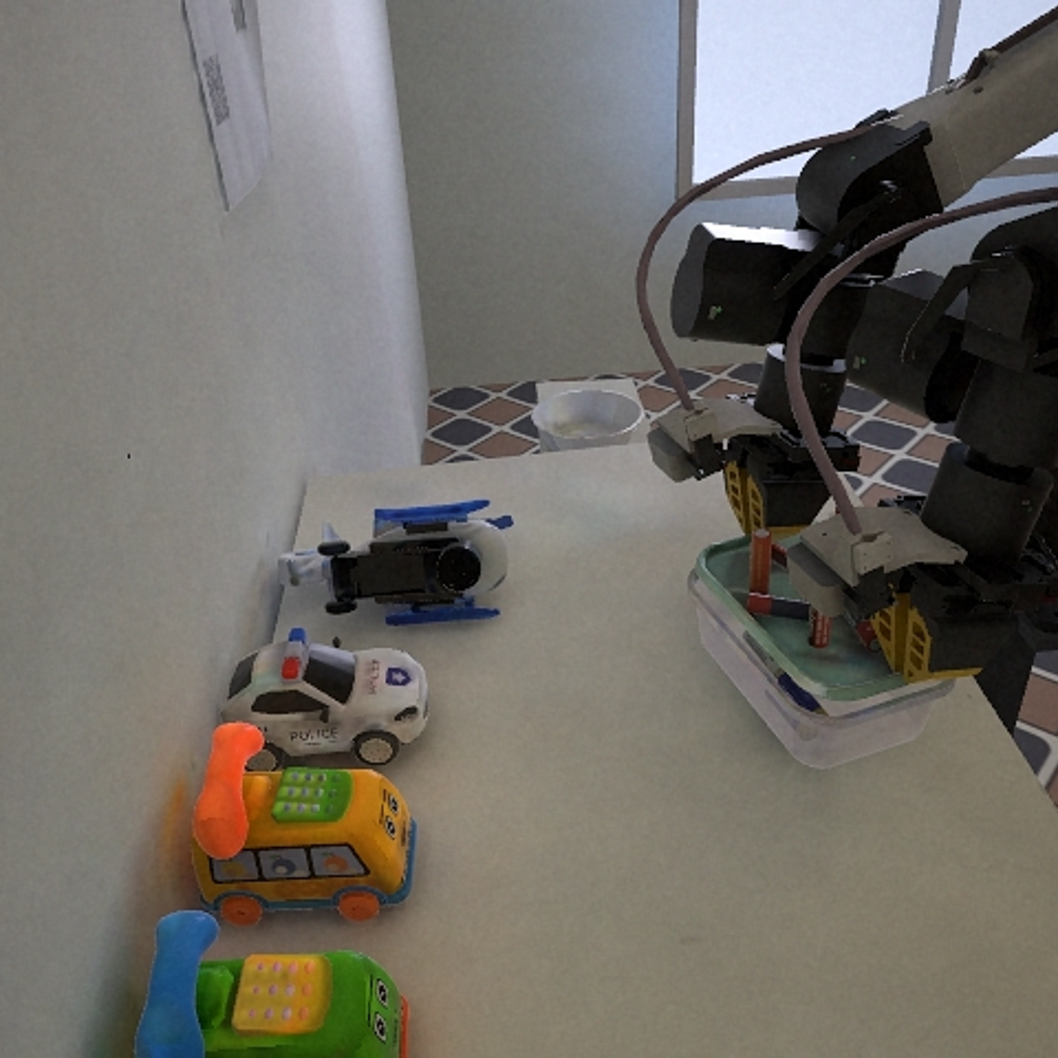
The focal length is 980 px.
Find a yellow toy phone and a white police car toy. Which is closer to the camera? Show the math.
Yellow toy phone: pixel (325, 849), depth ~ 54.2 cm
White police car toy: pixel (316, 682), depth ~ 65.1 cm
Comparison: 54.2 < 65.1
Answer: yellow toy phone
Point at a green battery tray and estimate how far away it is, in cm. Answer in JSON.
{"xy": [849, 673], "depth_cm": 60.6}
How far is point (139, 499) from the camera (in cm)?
54.4
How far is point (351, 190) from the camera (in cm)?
152.8
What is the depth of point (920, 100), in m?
0.614
